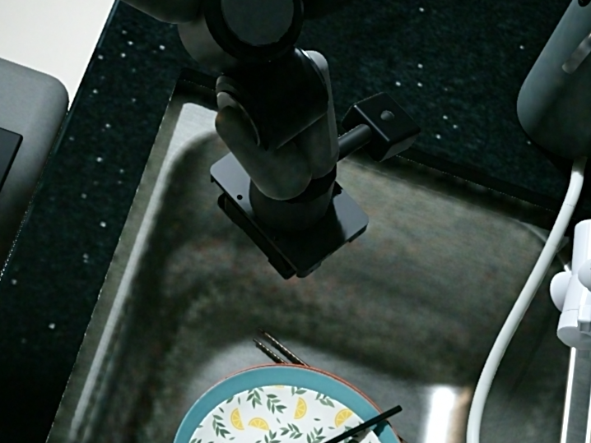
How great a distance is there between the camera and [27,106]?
187.9 cm

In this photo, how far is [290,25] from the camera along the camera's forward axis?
79.5 cm

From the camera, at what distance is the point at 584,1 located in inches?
42.80

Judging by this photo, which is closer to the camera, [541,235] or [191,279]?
[541,235]

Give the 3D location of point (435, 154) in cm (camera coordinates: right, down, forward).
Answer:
(12.2, -5.8, 116.4)

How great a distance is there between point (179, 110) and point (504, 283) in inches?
13.61

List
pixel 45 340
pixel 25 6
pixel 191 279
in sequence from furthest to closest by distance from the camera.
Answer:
pixel 25 6, pixel 191 279, pixel 45 340

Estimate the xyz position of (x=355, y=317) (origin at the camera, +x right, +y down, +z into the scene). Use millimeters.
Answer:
(59, 95, 1323)

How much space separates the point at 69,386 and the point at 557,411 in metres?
0.405

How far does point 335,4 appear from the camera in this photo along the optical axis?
4.019 feet

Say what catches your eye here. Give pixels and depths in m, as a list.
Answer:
- hose (494, 356): 1.194 m

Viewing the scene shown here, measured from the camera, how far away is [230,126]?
82.9 cm

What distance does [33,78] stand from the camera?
75.07 inches

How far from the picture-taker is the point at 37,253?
3.306ft

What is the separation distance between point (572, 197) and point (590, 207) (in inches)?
1.11

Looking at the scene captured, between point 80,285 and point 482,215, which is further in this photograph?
point 482,215

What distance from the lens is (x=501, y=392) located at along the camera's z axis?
4.115 ft

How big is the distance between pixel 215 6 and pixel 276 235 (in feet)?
0.641
